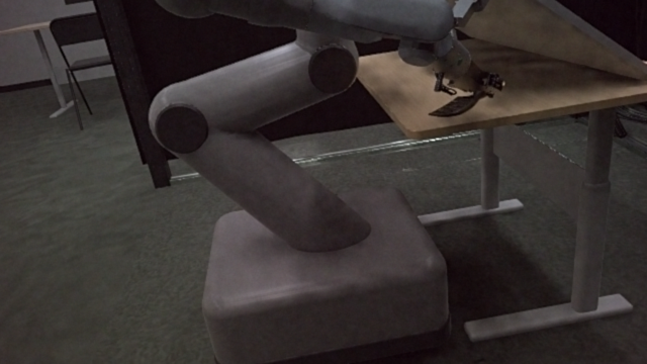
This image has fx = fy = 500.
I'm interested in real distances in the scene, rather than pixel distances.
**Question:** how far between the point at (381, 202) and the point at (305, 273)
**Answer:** 36.8 centimeters

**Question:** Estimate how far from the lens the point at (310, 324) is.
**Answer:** 111.3 centimeters

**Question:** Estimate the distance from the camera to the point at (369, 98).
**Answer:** 248.1 centimeters

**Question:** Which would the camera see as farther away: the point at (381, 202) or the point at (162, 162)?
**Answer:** the point at (162, 162)

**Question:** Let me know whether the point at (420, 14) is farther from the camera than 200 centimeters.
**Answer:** nope

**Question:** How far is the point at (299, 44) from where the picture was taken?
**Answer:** 106.9 centimeters

